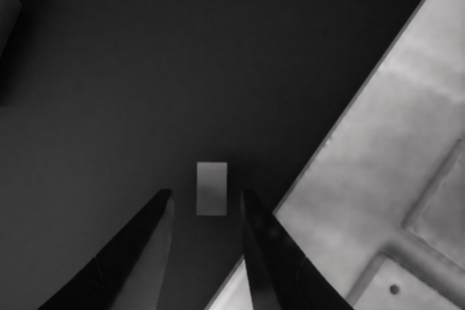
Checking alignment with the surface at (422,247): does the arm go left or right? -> right
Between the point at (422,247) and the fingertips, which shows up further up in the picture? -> the fingertips
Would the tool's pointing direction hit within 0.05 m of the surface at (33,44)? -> no
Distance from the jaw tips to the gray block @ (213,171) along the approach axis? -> about 11 mm
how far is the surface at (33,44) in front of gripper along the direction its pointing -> about 70 mm
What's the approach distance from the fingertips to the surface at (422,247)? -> about 7 mm
